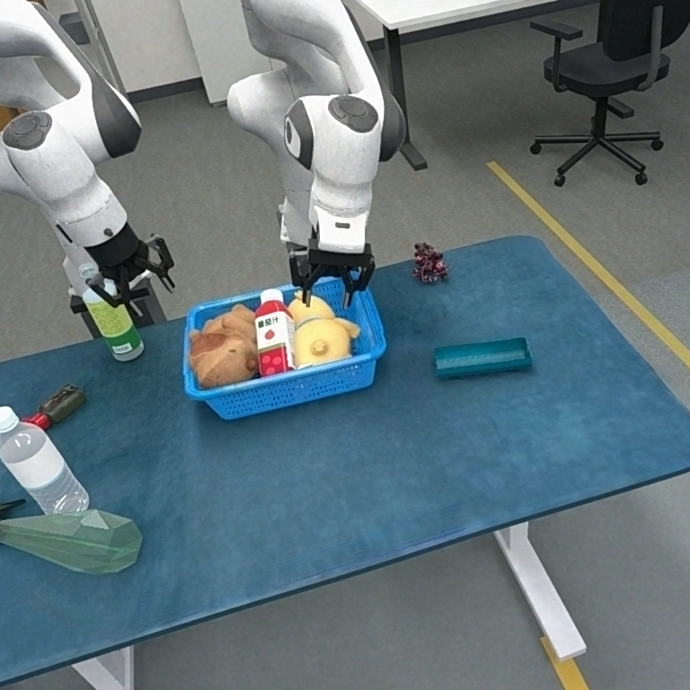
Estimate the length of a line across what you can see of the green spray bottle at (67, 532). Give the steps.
Actual span ≈ 7.5 cm
Edges: (59, 564), (74, 511)
Apparent span = sqrt((74 - 59)^2 + (564 - 511)^2) = 55 px
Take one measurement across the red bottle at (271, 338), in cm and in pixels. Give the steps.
Actual span ≈ 6.6 cm
Edges: (257, 340), (294, 336)
Apparent span = sqrt((294 - 257)^2 + (340 - 336)^2) = 37 px
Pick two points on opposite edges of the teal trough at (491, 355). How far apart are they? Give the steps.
Actual span ≈ 17.5 cm
Edges: (434, 362), (530, 351)
Apparent span = sqrt((530 - 434)^2 + (362 - 351)^2) = 97 px
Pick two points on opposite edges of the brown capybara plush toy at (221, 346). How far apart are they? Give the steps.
Actual span ≈ 12.1 cm
Edges: (187, 355), (256, 339)
Apparent span = sqrt((256 - 187)^2 + (355 - 339)^2) = 71 px
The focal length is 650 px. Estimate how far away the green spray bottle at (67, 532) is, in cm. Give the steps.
Depth = focal length * actual span / apparent span = 650 * 7.5 / 55 = 88.6 cm
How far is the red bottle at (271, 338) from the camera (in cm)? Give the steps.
Depth = focal length * actual span / apparent span = 650 * 6.6 / 37 = 115.9 cm
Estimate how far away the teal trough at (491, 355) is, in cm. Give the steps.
Depth = focal length * actual span / apparent span = 650 * 17.5 / 97 = 117.3 cm
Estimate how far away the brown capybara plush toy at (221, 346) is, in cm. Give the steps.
Depth = focal length * actual span / apparent span = 650 * 12.1 / 71 = 110.8 cm
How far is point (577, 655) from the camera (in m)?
1.497
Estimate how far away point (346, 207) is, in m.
0.918
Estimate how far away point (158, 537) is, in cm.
100.1
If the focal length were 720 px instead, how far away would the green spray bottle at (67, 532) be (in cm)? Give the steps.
Depth = focal length * actual span / apparent span = 720 * 7.5 / 55 = 98.2 cm
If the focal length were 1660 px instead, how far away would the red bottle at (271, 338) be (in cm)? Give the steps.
Depth = focal length * actual span / apparent span = 1660 * 6.6 / 37 = 296.1 cm
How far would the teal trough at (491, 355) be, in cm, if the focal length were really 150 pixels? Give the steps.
Depth = focal length * actual span / apparent span = 150 * 17.5 / 97 = 27.1 cm
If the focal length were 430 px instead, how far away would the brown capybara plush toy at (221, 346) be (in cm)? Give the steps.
Depth = focal length * actual span / apparent span = 430 * 12.1 / 71 = 73.3 cm
